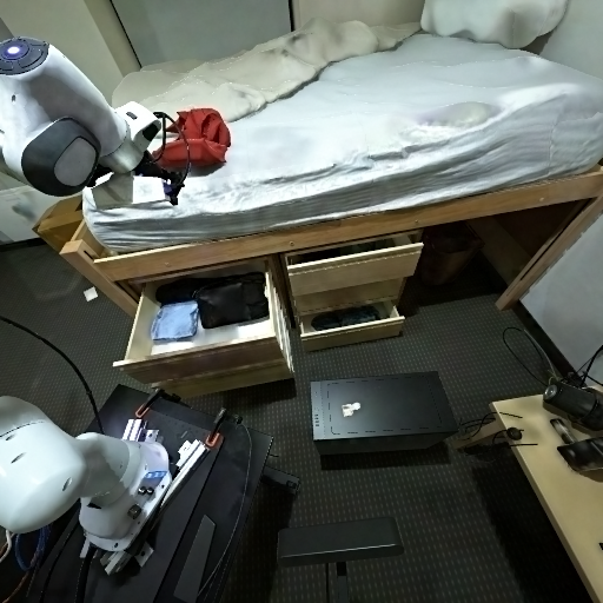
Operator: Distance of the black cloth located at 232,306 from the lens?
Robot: Around 119.7 cm.
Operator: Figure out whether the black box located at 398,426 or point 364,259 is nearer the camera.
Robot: The black box located at 398,426 is closer to the camera.
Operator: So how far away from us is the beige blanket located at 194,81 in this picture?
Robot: The camera is 117.6 cm from the beige blanket located at 194,81.
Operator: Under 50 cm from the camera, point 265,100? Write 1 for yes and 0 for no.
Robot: 0
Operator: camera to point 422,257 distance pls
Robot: Around 185.3 cm.
